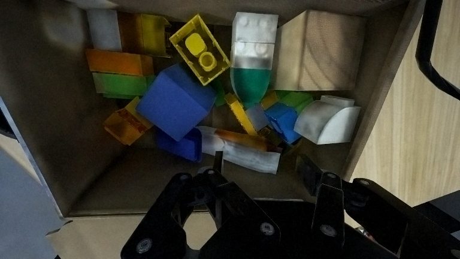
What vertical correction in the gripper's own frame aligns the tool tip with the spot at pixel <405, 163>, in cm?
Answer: Down 6.2 centimetres.
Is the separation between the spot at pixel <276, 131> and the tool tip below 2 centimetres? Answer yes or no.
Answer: No.
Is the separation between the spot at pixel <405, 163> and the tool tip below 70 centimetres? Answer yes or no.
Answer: Yes.
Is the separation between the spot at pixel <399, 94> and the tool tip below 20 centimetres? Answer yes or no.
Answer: No.
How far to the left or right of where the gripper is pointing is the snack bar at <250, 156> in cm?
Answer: Left 0.8 centimetres.
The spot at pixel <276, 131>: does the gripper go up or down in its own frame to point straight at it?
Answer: Up.
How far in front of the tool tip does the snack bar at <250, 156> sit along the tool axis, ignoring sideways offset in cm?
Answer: 0.8 centimetres.
